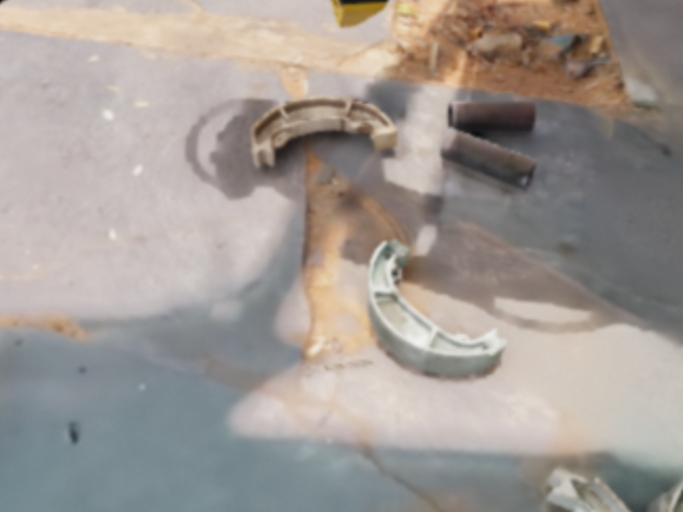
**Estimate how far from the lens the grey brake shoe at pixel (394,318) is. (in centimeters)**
40.8 cm

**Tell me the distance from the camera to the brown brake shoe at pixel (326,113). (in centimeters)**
56.2 cm

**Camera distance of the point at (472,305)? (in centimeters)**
43.2 cm

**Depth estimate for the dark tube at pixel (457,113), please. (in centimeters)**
54.7 cm

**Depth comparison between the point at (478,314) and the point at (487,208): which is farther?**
the point at (487,208)

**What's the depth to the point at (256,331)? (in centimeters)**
42.3 cm

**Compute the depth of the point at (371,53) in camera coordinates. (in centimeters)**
65.3 cm

